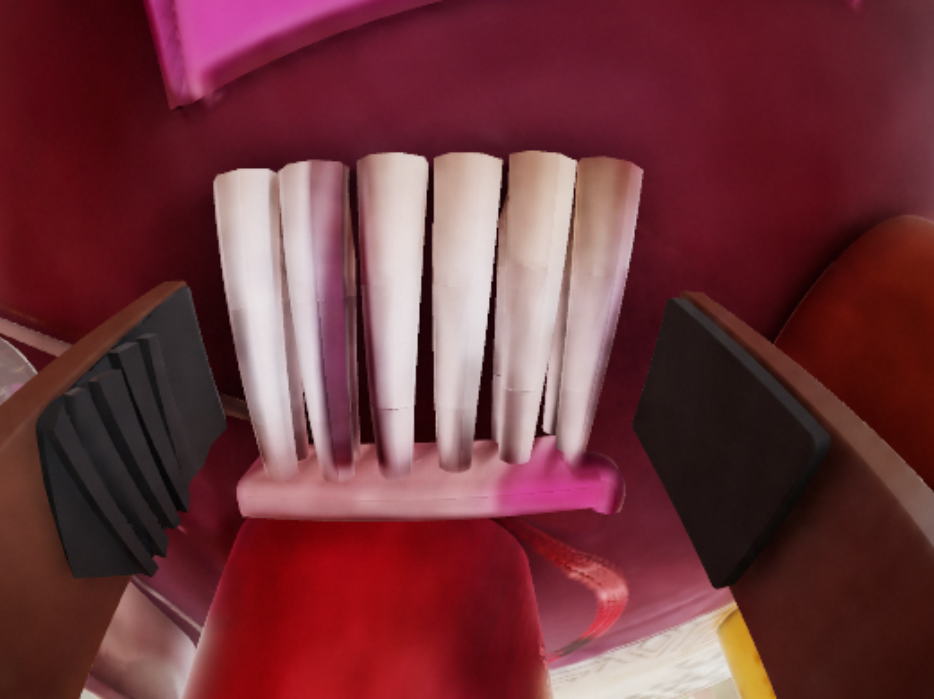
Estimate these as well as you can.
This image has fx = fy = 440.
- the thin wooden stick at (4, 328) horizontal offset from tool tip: 0.117 metres left
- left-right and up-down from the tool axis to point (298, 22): 0.021 metres left, 0.054 metres up
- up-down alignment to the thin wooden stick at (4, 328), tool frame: 0.002 metres up
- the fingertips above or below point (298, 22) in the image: below
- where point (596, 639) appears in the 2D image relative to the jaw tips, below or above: below
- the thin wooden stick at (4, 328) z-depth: 0.074 metres
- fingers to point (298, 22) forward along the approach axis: 0.015 metres
